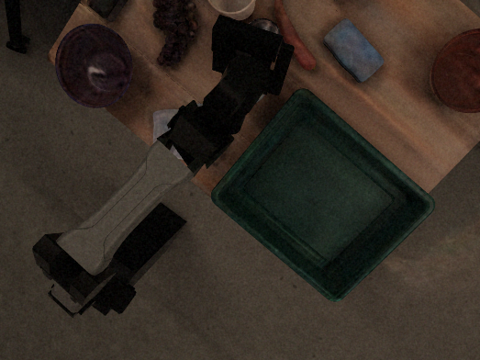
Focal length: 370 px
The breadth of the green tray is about 13.1 in.
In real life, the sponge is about 4.5 in long.
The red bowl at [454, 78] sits 27.1 in from the camera.
